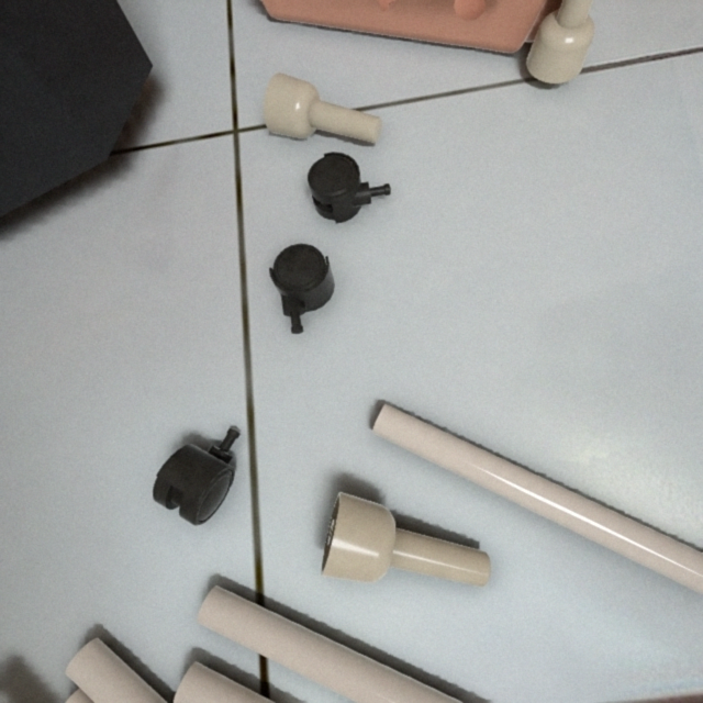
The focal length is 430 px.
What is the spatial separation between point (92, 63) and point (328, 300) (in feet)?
0.679

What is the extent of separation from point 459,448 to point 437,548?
0.053 metres

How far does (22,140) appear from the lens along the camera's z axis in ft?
0.831

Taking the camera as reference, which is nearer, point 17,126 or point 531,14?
point 17,126

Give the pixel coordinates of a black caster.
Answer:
[210,479]

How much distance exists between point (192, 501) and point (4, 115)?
239mm

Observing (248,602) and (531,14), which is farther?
(531,14)

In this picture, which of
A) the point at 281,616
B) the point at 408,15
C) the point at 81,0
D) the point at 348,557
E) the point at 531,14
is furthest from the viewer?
the point at 408,15

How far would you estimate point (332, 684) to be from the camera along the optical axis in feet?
0.682

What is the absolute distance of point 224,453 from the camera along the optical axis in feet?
0.835

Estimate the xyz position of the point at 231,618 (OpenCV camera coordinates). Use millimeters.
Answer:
(-62, 138, 220)

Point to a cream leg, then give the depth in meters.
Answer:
(557, 59), 0.306 meters

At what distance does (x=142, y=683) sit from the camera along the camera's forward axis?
22.2cm

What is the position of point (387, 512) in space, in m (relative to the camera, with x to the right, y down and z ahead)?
(0.019, 0.083, 0.221)

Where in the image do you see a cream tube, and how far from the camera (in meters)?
(679, 557), 0.211 meters

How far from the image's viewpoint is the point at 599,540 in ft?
0.724

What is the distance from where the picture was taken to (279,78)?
0.310 meters

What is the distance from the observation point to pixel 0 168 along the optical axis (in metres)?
0.259

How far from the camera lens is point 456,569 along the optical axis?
0.216m

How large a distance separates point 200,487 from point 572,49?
37.6 centimetres
